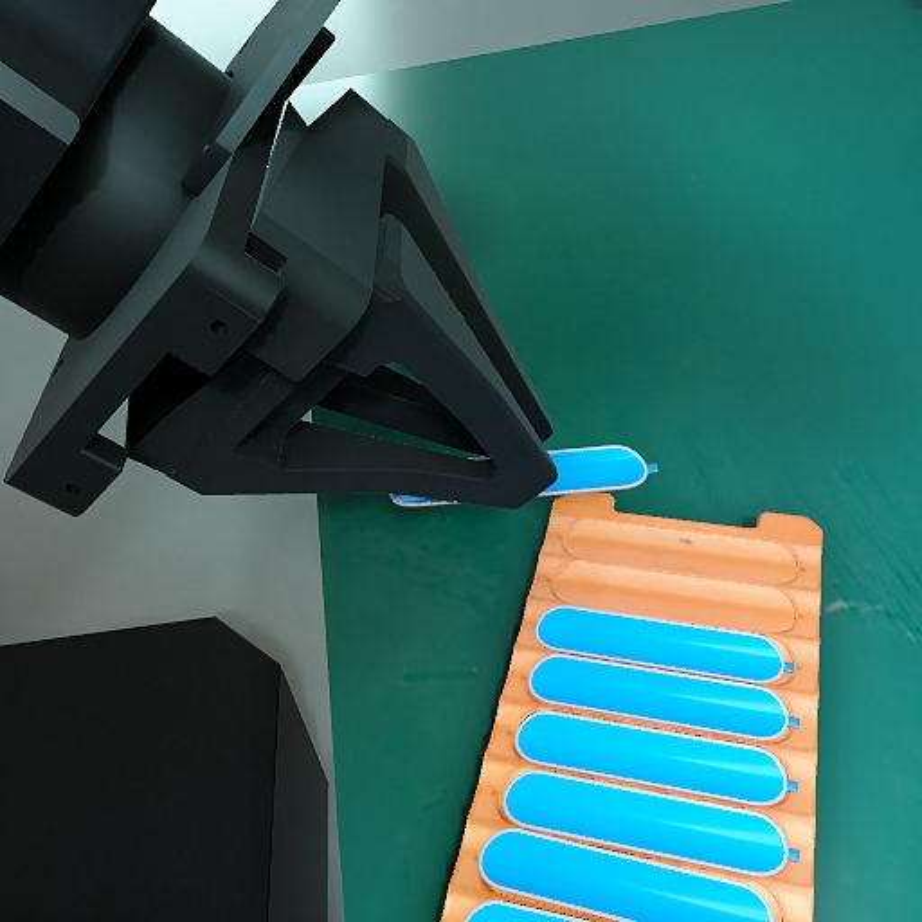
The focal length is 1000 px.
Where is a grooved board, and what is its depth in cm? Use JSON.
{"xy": [715, 589], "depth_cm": 26.3}
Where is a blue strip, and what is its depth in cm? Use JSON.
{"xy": [595, 460], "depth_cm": 24.0}
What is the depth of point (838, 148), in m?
0.44
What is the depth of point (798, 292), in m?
0.37
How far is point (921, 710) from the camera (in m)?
0.25
